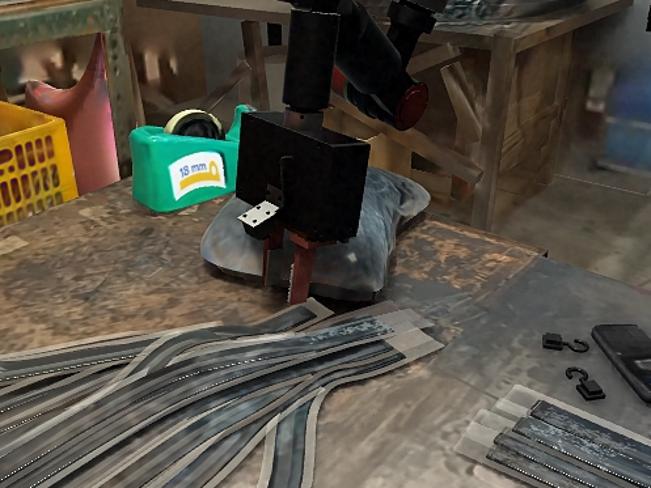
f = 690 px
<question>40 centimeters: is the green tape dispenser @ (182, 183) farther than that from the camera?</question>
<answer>yes</answer>
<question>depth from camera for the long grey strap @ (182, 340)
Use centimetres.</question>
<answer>65 centimeters</answer>
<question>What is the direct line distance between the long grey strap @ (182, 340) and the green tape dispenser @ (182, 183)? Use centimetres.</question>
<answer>36 centimeters</answer>
